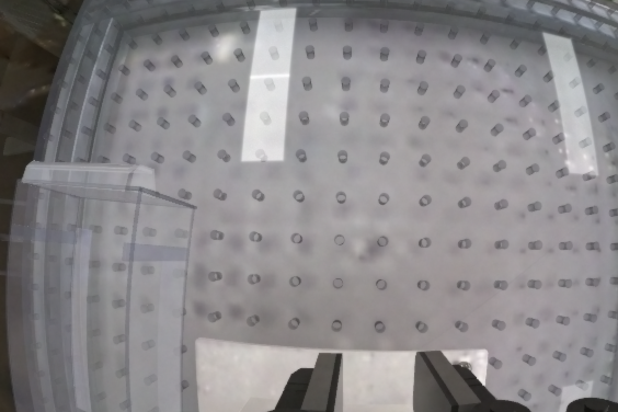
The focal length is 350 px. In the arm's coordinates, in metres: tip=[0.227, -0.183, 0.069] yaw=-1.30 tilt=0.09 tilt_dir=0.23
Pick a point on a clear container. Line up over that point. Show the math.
Clear container: pixel (106, 382)
Going straight down, the gripper lands at: (364, 326)
Gap right in the picture: about -0.179 m
Gap up in the picture: about -0.053 m
Picture right, in the arm's axes = (cos(yaw), sin(yaw)) = (cos(-1.30), sin(-1.30)) = (0.267, -0.964)
Picture up, in the arm's axes = (-sin(yaw), cos(yaw)) = (0.964, 0.267)
Move = gap right * picture right + gap up * picture up = -0.179 * (0.267, -0.964) + (-0.053) * (0.964, 0.267) = (-0.099, 0.158) m
Goal = tip + move = (0.227, -0.183) + (-0.099, 0.158) = (0.128, -0.025) m
Length of the move = sqrt((-0.099)^2 + 0.158^2) = 0.186 m
Lined up before moving (within 0.02 m)? 0.186 >= 0.02, so no
